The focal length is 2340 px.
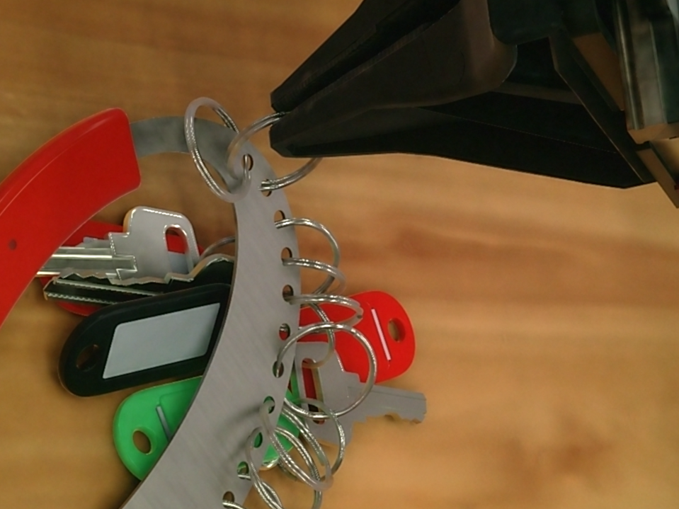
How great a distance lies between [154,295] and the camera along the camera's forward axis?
19.42 inches

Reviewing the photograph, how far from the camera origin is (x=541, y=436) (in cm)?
58.9

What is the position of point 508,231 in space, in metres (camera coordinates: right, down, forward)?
(0.044, -0.006, 0.606)

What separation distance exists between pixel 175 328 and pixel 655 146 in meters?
0.119

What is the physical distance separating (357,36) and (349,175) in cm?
11.4

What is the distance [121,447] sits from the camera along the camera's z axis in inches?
19.06

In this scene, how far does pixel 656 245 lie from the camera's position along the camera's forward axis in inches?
25.66

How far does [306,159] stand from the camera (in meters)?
0.558

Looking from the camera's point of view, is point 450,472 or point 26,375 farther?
point 450,472

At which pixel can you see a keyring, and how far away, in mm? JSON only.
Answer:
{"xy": [88, 161], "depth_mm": 458}

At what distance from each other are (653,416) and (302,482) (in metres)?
0.145

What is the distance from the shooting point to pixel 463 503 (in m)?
0.559

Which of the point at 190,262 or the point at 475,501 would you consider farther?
the point at 475,501

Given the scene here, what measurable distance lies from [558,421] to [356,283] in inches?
2.90

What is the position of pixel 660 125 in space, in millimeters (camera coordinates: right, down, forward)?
(52, -21, 375)

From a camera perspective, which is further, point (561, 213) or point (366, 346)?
point (561, 213)

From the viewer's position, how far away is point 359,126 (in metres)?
0.480

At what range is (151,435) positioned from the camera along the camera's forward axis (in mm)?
490
